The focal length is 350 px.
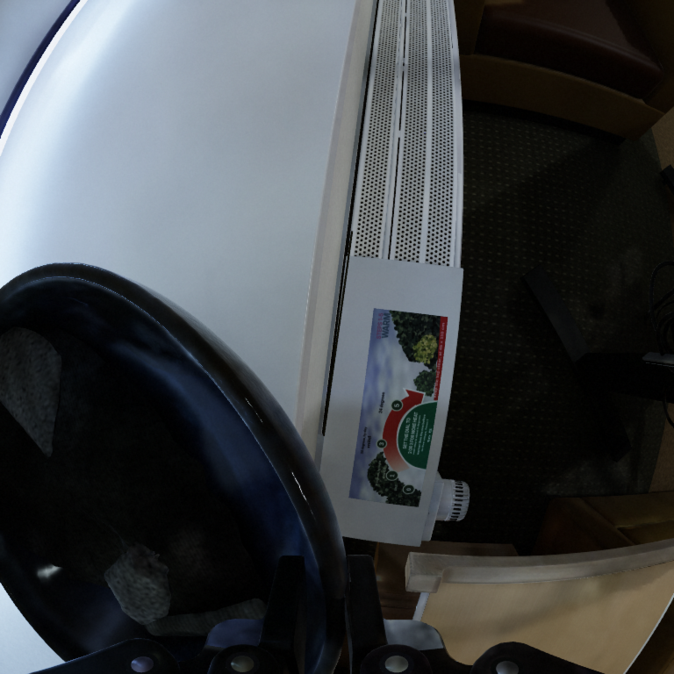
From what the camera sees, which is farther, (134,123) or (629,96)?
(629,96)

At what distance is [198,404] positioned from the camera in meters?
0.12

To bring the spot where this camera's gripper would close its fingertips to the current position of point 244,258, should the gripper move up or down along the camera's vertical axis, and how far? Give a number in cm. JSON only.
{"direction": "up", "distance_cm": 11.5}

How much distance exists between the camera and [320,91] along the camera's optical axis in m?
0.18

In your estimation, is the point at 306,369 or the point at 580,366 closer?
the point at 306,369

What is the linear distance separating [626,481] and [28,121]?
1.63 meters

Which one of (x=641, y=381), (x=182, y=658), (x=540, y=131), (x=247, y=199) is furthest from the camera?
(x=540, y=131)

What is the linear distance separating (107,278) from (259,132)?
0.538 ft

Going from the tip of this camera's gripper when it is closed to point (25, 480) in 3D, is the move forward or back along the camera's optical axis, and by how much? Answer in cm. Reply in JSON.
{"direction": "forward", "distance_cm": 3.4}

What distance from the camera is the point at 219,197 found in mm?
193

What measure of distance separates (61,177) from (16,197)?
9.7 cm

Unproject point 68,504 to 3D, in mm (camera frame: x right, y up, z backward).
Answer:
(-126, -79, -117)

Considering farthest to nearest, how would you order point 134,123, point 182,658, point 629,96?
1. point 629,96
2. point 134,123
3. point 182,658

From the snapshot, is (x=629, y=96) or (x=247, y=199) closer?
(x=247, y=199)

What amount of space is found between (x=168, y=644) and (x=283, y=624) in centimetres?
12.3

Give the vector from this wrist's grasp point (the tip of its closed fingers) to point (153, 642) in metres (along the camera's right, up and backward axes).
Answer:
(-0.031, 0.014, 0.044)

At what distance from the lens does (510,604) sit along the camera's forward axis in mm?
230

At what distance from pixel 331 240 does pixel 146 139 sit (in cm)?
18.2

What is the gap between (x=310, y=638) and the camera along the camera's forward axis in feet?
0.27

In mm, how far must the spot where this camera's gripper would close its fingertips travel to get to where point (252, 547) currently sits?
47

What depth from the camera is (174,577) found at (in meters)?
0.11

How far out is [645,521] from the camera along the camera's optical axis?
0.56 m

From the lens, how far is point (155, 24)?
22.1 centimetres

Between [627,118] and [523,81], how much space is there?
0.38 meters

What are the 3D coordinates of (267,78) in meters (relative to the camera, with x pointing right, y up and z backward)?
(-0.048, 0.179, -0.192)

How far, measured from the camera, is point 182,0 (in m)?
0.22

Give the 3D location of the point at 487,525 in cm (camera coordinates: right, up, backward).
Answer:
(45.3, -56.6, -87.6)
